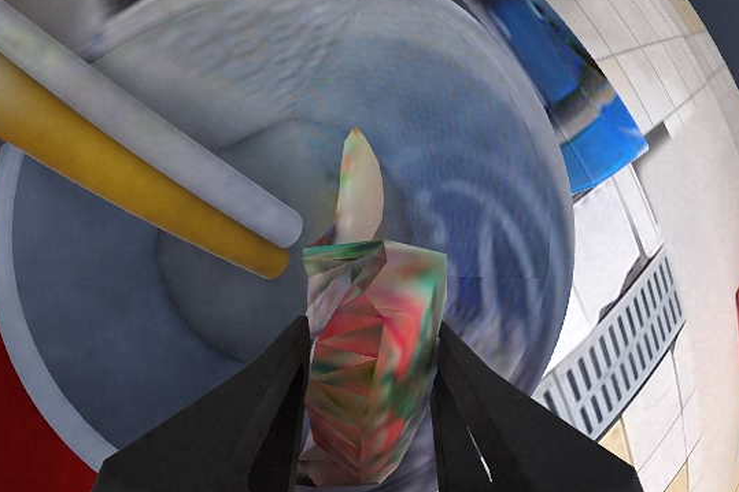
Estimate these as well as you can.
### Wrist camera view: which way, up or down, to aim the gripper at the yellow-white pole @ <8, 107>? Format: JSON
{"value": "up"}

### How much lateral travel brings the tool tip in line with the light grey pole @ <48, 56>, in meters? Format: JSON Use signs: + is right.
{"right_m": -0.122}

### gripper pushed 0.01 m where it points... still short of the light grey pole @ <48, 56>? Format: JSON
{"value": true}

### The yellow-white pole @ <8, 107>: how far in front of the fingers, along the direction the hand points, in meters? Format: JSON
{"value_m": 0.006}

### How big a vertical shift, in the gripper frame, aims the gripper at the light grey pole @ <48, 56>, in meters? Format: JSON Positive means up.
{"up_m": 0.101}

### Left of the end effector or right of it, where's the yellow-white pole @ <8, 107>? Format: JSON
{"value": "left"}

